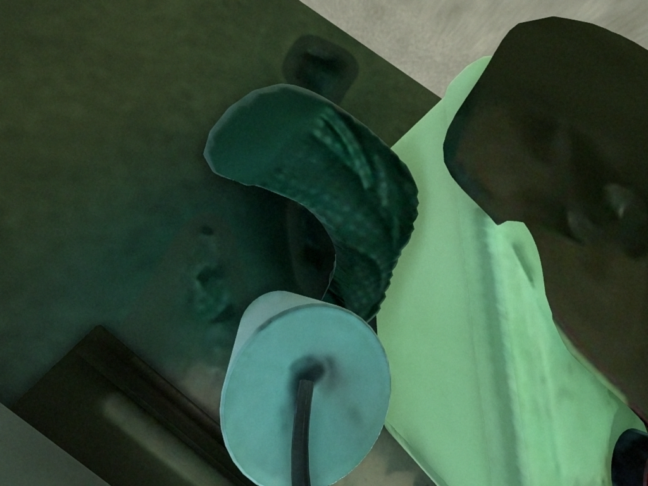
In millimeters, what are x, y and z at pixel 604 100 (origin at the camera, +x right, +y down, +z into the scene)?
(114, -58, 94)

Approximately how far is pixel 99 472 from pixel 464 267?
0.203 m

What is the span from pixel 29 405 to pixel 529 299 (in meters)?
0.225

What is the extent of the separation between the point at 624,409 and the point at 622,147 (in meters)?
0.099

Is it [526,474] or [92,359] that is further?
[92,359]

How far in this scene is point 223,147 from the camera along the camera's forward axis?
0.430 ft

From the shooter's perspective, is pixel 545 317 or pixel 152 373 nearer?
pixel 545 317

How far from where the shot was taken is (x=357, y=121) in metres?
0.127

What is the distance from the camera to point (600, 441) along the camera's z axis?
81mm

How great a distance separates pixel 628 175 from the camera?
0.088m

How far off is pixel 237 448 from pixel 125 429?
11.4 cm

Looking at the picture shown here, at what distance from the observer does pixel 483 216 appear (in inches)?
3.64

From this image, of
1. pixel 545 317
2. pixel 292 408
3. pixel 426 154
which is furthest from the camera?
pixel 426 154

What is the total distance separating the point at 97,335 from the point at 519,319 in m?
0.195

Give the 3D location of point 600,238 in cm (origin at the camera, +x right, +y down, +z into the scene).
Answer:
(10.5, -0.2, 8.9)

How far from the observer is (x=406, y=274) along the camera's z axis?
0.141 metres

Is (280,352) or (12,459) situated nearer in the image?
(280,352)

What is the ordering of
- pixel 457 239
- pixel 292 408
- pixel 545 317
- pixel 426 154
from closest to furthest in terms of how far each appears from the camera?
pixel 292 408, pixel 545 317, pixel 457 239, pixel 426 154

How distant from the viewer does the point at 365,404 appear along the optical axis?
2.71 inches

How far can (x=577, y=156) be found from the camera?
0.286 ft

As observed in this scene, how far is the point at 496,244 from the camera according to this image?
8.8 cm

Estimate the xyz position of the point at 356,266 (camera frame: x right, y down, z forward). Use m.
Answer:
(0.018, 0.013, 0.131)

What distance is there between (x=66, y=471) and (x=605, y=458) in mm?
207
